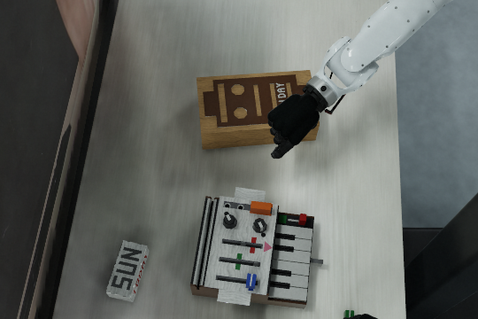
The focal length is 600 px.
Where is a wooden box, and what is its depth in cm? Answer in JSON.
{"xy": [262, 133], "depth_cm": 137.1}
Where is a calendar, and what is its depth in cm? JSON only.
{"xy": [134, 268], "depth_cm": 123.4}
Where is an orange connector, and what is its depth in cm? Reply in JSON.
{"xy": [266, 207], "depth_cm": 124.0}
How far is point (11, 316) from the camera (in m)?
1.105
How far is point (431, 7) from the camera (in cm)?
118.8
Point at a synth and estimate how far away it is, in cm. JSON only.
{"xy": [285, 254], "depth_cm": 125.9}
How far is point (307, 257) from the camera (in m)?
1.260
